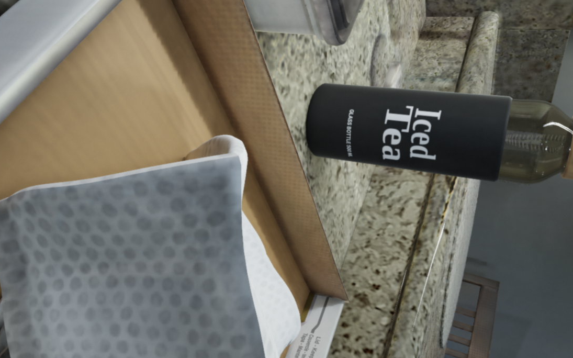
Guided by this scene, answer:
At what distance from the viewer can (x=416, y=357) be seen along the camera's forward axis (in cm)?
50.9

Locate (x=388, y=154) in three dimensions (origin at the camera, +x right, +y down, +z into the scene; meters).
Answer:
(0.087, -0.021, 0.397)

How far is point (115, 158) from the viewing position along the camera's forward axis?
21.6 centimetres

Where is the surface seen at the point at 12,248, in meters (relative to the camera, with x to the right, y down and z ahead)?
(-0.091, 0.023, 0.151)

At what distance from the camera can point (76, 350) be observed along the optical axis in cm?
14.9

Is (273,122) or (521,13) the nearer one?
(273,122)

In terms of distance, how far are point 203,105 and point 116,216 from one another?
14.8 centimetres

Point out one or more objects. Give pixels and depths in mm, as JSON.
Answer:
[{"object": "iced tea bottle", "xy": [351, 122], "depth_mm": 401}, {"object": "chair", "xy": [484, 313], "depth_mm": 1498}]

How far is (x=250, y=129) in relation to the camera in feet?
0.984

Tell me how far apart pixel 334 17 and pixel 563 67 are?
734 mm

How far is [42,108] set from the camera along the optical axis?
178mm

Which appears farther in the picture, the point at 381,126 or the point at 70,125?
the point at 381,126

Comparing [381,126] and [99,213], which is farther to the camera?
[381,126]

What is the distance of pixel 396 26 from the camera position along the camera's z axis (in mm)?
655

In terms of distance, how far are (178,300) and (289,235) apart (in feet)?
0.874

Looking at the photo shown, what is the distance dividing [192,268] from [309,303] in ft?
1.225

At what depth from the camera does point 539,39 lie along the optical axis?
78.2cm

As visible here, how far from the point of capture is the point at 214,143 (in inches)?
7.50
